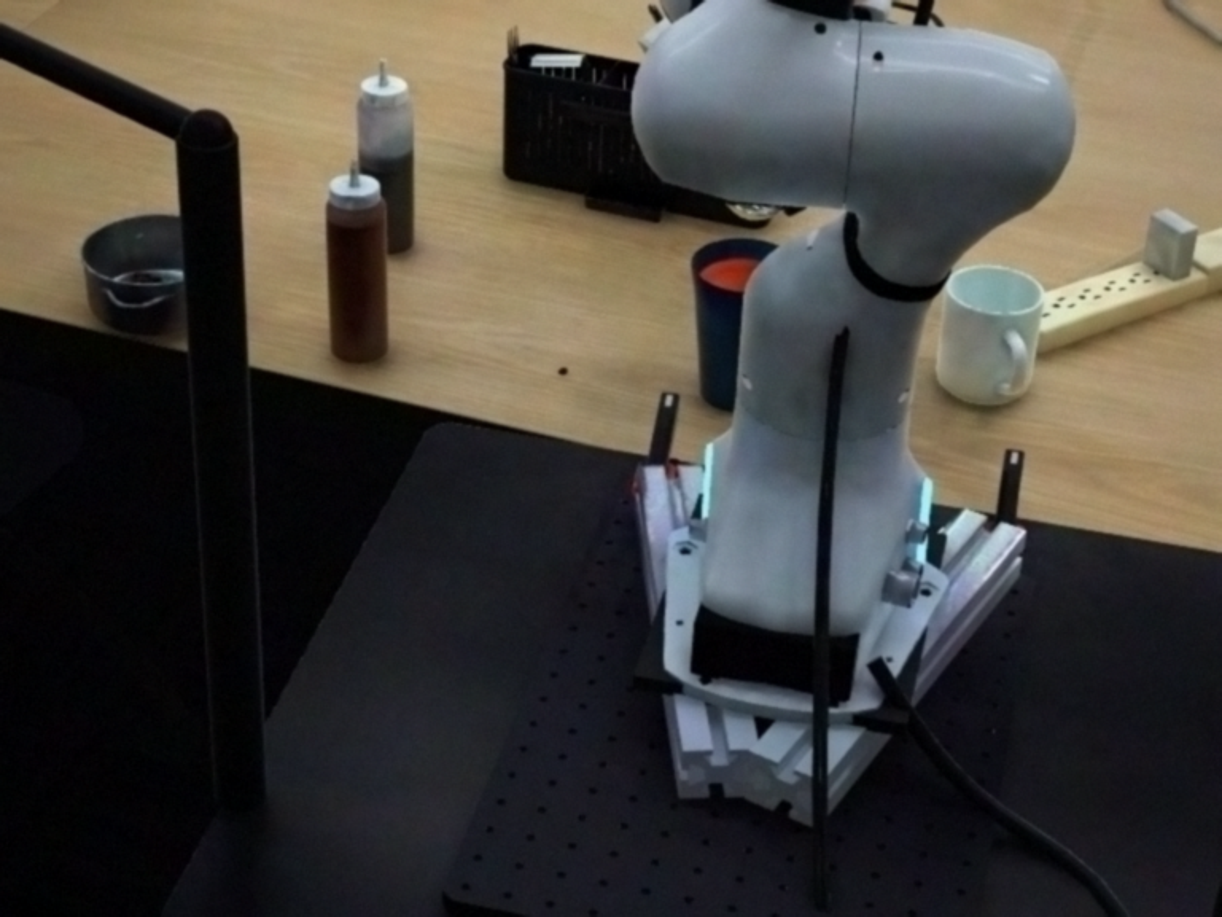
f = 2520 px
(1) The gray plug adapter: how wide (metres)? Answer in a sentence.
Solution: The physical width of the gray plug adapter comes out to 0.04 m.
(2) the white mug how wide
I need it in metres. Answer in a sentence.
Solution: Edge to edge, the white mug spans 0.08 m.
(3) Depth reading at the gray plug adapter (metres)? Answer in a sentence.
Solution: The gray plug adapter is at a depth of 2.15 m.
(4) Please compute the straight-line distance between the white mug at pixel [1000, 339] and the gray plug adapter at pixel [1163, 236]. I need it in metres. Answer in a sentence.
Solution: The direct distance between the white mug at pixel [1000, 339] and the gray plug adapter at pixel [1163, 236] works out to 0.25 m.
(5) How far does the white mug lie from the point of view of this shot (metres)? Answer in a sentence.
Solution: The white mug has a depth from the camera of 1.98 m.
